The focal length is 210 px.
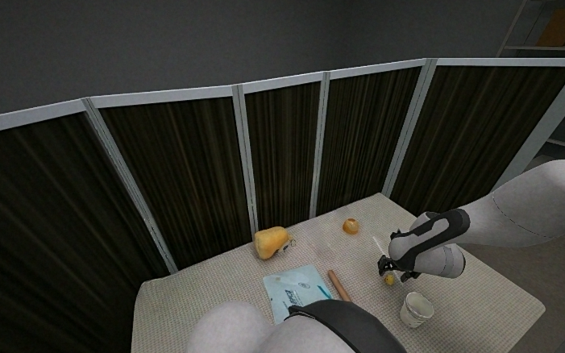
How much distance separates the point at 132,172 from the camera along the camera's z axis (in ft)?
2.467

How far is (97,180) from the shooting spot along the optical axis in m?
0.671

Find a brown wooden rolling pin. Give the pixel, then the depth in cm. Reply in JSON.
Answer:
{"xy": [332, 275], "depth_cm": 85.4}

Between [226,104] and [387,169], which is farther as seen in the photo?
[387,169]

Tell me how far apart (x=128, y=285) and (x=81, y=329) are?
0.186 meters

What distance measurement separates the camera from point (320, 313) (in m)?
0.178

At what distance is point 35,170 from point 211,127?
0.493 meters

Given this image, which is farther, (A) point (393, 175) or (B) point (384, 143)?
(A) point (393, 175)

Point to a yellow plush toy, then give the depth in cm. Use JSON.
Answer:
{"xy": [276, 234], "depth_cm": 93.9}

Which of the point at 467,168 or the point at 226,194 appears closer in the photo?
the point at 226,194

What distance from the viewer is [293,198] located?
1.158m

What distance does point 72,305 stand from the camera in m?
0.718

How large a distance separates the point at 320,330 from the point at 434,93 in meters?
1.448

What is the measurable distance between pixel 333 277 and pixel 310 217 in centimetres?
51.0

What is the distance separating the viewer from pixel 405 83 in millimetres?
1147

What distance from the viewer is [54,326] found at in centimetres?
68.8

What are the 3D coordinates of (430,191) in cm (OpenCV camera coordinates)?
(103.7, 10.3, 151.1)

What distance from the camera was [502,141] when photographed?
1212 mm

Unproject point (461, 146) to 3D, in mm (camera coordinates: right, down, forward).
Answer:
(1069, -184, 1295)
